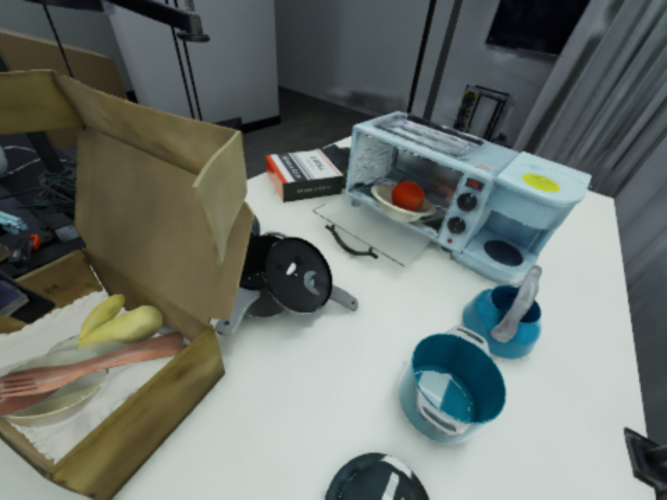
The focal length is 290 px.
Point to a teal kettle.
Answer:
(499, 325)

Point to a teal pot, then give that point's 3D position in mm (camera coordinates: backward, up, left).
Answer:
(459, 400), at (-395, -213, -179)

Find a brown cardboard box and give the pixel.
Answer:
(174,218)

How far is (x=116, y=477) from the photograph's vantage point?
0.970 feet

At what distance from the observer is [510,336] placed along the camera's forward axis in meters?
0.405

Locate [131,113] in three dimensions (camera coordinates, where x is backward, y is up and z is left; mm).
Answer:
(-288, 130, 190)

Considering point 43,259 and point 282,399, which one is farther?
point 43,259

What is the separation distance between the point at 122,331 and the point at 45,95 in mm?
270

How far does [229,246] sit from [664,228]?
5.288 feet

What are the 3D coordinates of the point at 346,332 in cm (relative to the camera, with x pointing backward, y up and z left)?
(-46.9, -13.5, -2.4)

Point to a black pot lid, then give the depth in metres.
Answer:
[314, 277], 0.472 metres

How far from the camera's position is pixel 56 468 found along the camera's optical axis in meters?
0.236

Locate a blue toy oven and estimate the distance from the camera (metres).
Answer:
(496, 192), 0.490 metres

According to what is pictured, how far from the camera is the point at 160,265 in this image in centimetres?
35.7

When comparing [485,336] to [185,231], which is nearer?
[185,231]

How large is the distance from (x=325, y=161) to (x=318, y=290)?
0.463 meters

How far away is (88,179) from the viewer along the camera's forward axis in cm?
38.3

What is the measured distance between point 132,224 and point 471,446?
0.503m

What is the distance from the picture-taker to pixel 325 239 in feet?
2.110

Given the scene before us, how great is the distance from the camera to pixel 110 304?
38.0 cm

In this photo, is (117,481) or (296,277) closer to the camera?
(117,481)

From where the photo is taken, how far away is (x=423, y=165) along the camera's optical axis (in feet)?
2.433
